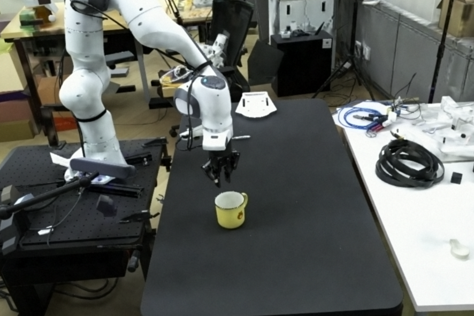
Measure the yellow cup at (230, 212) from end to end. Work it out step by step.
True span: about 12.1 cm
Opposite edges: (230, 191), (230, 228)
Apparent span = 228 - 191 = 37 px
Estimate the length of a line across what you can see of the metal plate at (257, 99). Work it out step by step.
True span: about 17.4 cm
Opposite edges: (237, 107), (274, 105)
Apparent span = sqrt((274 - 237)^2 + (107 - 105)^2) = 37 px
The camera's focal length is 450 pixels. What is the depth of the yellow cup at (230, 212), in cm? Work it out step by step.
Depth = focal length * true span / apparent span = 450 * 12.1 / 37 = 147.2 cm
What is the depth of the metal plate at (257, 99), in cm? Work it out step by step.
Depth = focal length * true span / apparent span = 450 * 17.4 / 37 = 211.6 cm
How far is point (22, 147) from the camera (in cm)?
193.7
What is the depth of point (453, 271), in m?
1.285
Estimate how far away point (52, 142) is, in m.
1.881
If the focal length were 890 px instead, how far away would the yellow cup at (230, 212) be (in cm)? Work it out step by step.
Depth = focal length * true span / apparent span = 890 * 12.1 / 37 = 291.1 cm
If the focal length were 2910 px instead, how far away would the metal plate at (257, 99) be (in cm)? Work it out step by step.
Depth = focal length * true span / apparent span = 2910 * 17.4 / 37 = 1368.5 cm
